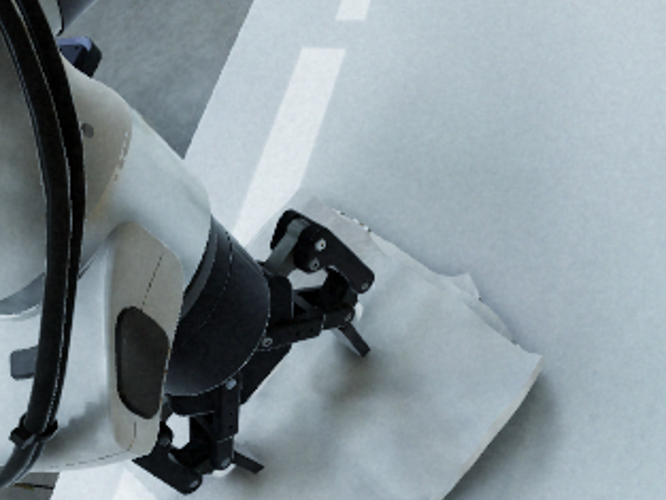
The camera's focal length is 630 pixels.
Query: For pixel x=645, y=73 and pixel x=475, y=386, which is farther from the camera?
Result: Pixel x=645, y=73
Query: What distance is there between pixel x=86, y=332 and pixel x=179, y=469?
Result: 0.143 metres
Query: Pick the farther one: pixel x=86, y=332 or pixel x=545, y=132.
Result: Pixel x=545, y=132
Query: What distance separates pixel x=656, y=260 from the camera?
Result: 0.356 metres
